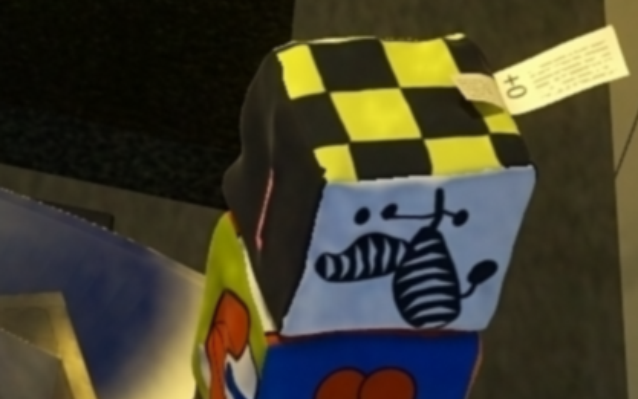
By what amount is the point at (97, 233) deeper than the point at (508, 71)? -> 26 cm.
By what amount is the point at (40, 265) deeper than the point at (198, 350)? -> 17 cm.
The point at (198, 350) is how far from the point at (225, 28)? -> 40 cm.
How far away from the viewer does the point at (210, 272) sit? -> 104 cm.
Camera-to-point at (225, 28) range? -> 143 cm.
Tell me how far into the scene the point at (491, 346) sits, measured from the camera. -> 283 cm.
how far apart the point at (97, 233) and the point at (210, 272) -> 21 cm.
